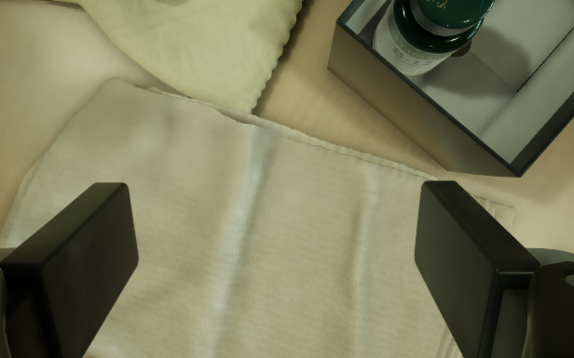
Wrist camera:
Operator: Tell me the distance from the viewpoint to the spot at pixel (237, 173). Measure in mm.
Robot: 302 millimeters.
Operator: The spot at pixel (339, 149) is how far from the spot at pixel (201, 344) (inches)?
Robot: Around 7.0 inches, point to point.
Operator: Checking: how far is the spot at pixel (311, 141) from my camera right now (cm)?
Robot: About 31.8 centimeters.
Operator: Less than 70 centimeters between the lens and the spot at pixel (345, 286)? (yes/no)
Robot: yes
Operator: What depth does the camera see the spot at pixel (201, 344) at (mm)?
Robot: That's 318 millimeters.
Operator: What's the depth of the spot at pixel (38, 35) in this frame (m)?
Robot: That's 0.329 meters.
